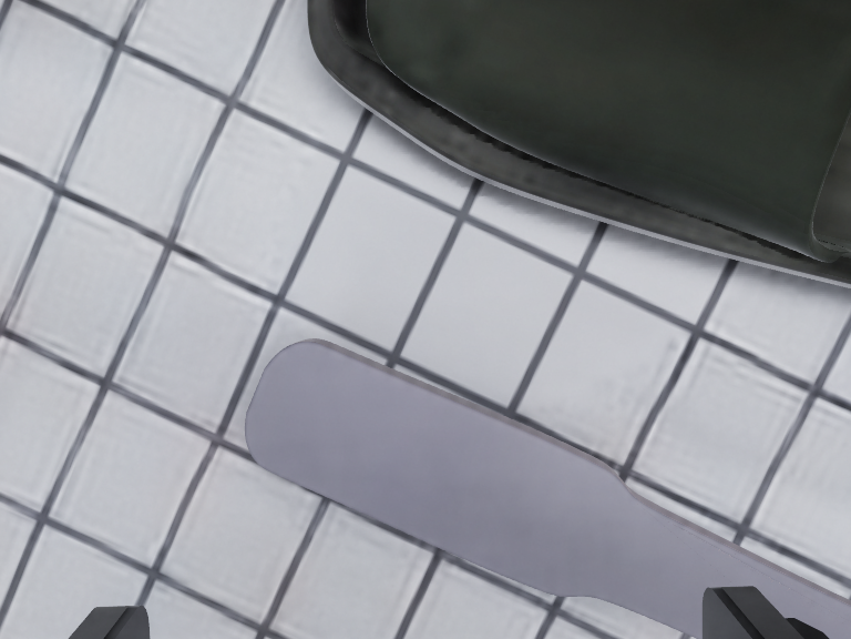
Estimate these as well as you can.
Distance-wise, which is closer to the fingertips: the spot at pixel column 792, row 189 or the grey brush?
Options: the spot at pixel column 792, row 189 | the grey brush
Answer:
the grey brush
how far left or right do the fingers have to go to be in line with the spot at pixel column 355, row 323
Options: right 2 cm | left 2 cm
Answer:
left 2 cm
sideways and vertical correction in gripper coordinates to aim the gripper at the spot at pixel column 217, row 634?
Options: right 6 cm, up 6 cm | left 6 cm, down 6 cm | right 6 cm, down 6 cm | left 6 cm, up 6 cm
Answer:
left 6 cm, down 6 cm
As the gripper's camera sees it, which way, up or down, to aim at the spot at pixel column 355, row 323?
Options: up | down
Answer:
up
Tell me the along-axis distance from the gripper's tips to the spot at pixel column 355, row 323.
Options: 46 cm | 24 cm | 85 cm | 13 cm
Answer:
13 cm
